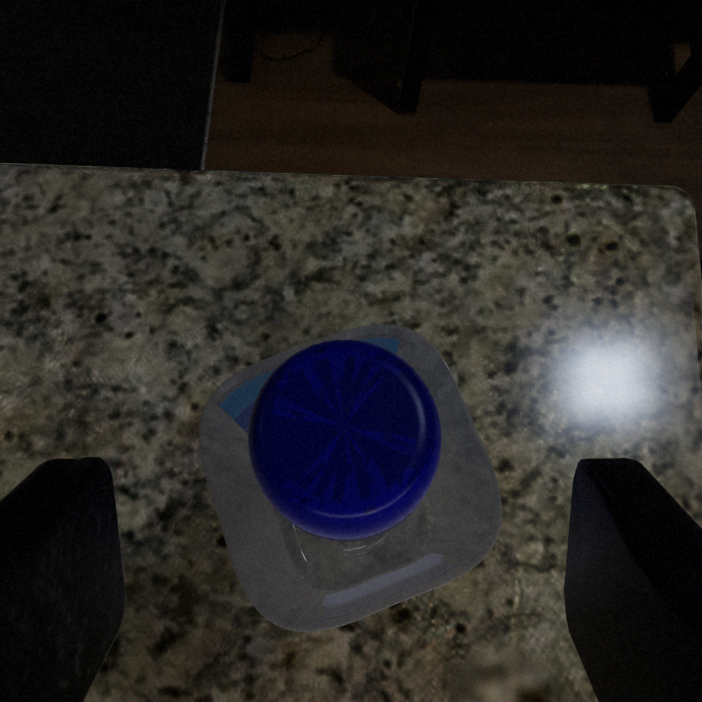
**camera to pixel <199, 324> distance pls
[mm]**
Looks like 288 mm.

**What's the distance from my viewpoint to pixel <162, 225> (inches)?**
About 12 in.

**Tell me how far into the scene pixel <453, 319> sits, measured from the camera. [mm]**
The depth is 288 mm.

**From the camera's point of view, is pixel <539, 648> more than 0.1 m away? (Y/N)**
Y

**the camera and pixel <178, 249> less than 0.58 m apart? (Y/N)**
Y

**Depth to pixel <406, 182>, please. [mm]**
I'd say 310 mm.

